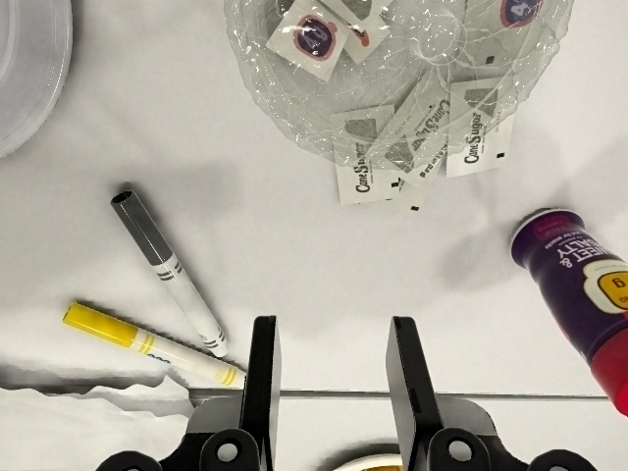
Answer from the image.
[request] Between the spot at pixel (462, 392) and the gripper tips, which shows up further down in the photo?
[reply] the spot at pixel (462, 392)
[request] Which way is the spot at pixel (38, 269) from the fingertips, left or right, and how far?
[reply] 18.0 cm left
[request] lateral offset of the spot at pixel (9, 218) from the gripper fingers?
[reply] 18.4 cm left
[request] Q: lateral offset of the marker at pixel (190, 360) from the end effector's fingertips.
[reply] 9.5 cm left
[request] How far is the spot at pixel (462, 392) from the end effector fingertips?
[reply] 30.8 cm
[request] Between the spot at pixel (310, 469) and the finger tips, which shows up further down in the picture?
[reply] the spot at pixel (310, 469)
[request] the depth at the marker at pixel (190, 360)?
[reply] 33.1 cm
